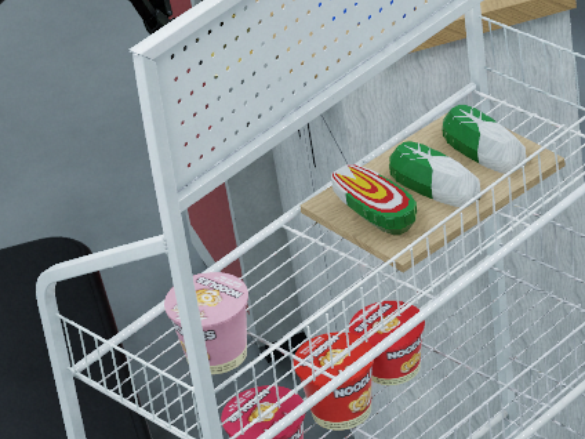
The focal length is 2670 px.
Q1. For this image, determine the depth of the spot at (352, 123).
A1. around 10.5 feet

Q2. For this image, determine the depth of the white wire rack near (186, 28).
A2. around 7.8 feet

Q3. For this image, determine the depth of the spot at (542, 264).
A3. around 10.7 feet

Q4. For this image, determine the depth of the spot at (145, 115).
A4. around 7.8 feet

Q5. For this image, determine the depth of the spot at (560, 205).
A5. around 9.6 feet

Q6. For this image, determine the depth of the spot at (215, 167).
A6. around 8.1 feet

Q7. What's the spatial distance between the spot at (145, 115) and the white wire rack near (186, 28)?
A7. around 0.3 feet

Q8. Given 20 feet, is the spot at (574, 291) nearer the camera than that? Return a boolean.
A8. true

